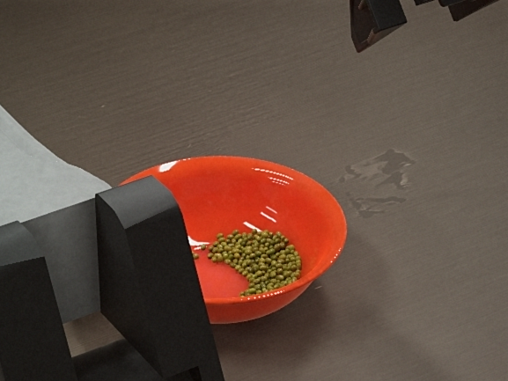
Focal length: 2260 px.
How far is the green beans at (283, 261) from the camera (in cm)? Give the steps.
True span: about 2.3 cm
Edges: (269, 267), (300, 256)
Span in pixels = sqrt((300 - 269)^2 + (267 - 256)^2) = 33 px
Distance from the camera = focal length * true span / span in pixels = 2260 * 2.3 / 33 = 157.5 cm
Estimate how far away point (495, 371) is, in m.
1.511
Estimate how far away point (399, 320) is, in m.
1.557
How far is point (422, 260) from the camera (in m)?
1.615
